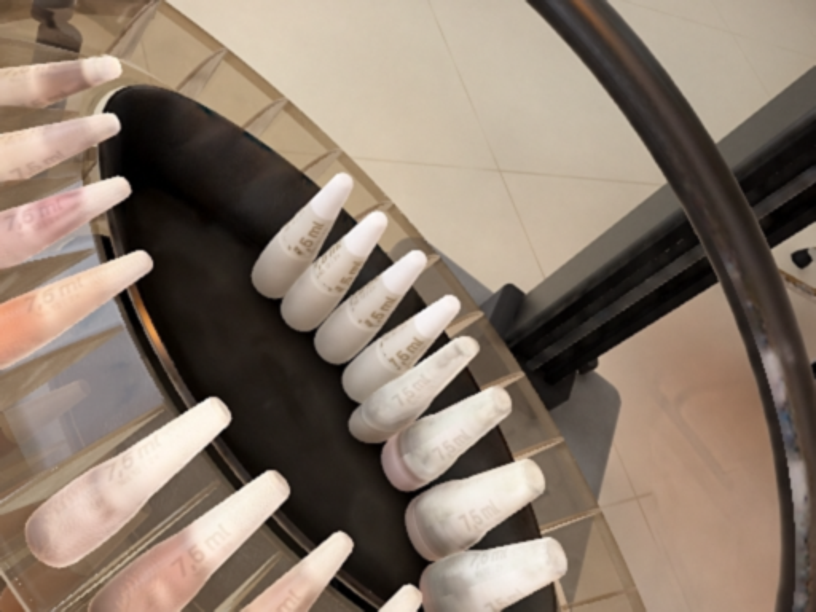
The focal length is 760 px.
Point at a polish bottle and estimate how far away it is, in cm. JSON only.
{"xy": [88, 506], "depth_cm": 26.9}
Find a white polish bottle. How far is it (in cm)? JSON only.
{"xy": [402, 466], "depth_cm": 35.3}
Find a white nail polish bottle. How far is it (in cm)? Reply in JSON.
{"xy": [308, 313], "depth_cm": 36.6}
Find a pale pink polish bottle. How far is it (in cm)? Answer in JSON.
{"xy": [24, 220], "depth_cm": 29.4}
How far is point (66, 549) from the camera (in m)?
0.273
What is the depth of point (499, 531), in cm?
35.7
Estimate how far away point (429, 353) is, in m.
0.380
